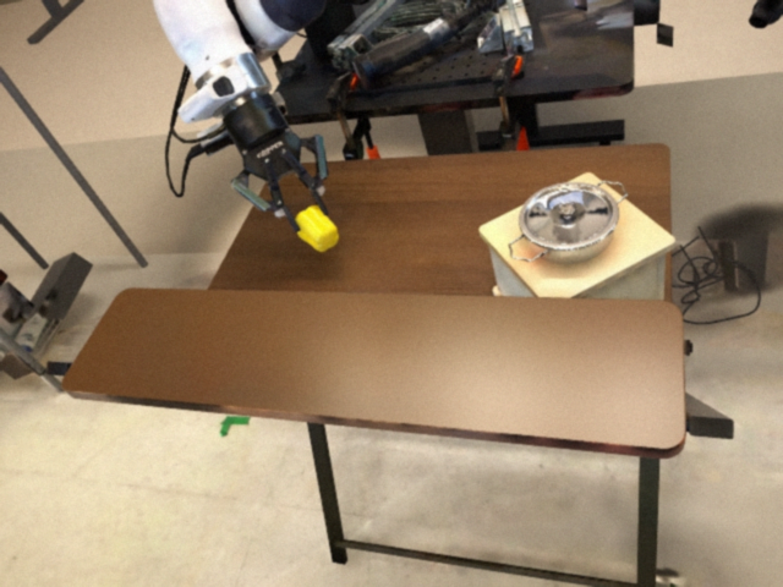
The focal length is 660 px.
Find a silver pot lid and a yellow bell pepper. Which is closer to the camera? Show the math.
Silver pot lid: at (586, 221), depth ≈ 65.8 cm
Yellow bell pepper: at (319, 228), depth ≈ 87.6 cm
Comparison: 65.8 < 87.6
Answer: silver pot lid
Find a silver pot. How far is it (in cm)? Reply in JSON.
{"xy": [573, 258], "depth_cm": 65.7}
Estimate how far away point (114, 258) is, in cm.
235.2
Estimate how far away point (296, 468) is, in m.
1.566
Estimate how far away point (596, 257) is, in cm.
66.4
